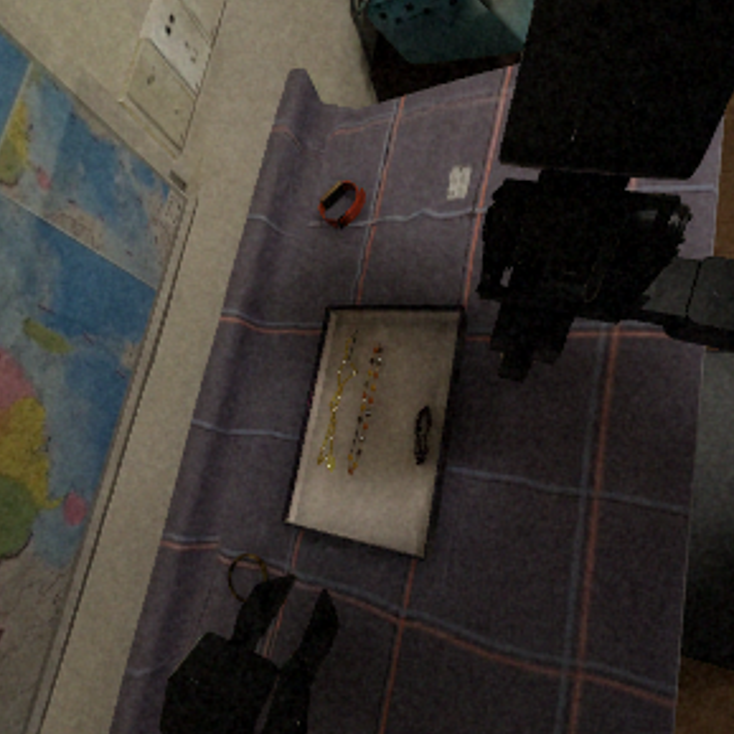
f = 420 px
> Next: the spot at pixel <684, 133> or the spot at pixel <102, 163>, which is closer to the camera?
The spot at pixel <684, 133> is closest.
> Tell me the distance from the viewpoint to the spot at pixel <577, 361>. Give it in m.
About 0.507 meters.
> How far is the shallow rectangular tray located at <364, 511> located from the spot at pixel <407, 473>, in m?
It's about 0.074 meters.
